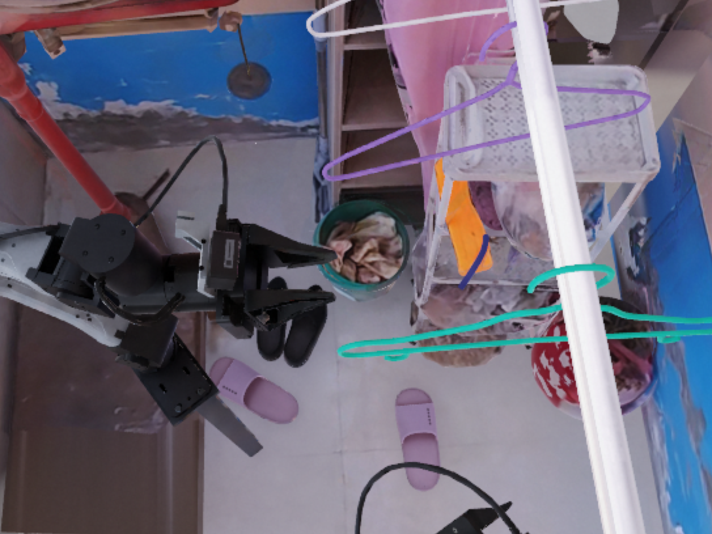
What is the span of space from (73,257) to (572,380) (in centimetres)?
161.5

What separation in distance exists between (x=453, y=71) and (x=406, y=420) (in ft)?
3.452

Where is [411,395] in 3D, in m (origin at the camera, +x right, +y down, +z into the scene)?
(0.149, 0.346, 2.169)

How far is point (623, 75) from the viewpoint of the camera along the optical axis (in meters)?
1.339

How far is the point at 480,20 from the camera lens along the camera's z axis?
1.376 meters

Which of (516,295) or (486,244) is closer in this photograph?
(486,244)

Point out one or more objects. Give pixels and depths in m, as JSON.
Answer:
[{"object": "pink slipper", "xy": [283, 410], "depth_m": 2.162}, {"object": "white hanger rail", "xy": [610, 469], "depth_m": 0.577}, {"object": "purple plastic hanger", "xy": [393, 135], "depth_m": 0.900}, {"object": "green plastic hanger", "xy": [402, 352], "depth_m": 0.838}]

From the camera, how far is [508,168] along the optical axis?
4.382ft

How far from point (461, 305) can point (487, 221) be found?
39.9 cm

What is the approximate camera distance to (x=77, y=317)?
987 mm

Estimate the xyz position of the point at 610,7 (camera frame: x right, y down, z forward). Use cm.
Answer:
(47.2, -48.2, 151.1)

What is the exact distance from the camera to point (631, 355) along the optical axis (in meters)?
2.093

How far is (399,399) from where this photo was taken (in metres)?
2.166

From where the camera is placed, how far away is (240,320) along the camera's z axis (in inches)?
30.43

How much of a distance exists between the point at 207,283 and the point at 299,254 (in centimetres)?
11.9

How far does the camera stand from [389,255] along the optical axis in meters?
2.221

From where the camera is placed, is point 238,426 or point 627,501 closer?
point 627,501
